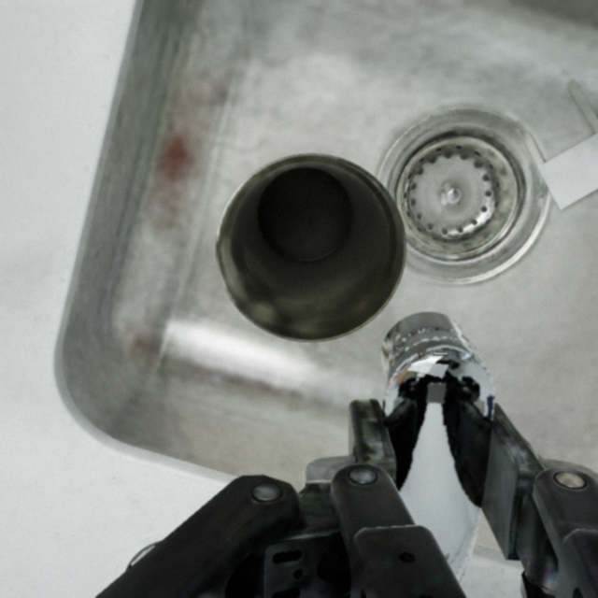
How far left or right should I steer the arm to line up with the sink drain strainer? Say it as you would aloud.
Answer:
Eighty-one millimetres to the right.
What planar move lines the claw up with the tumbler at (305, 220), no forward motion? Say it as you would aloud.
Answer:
Thirty millimetres to the left, twenty millimetres up.
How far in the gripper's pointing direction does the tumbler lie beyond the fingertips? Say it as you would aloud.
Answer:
Two hundred sixty-eight millimetres.
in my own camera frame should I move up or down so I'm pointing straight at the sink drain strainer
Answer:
Up.
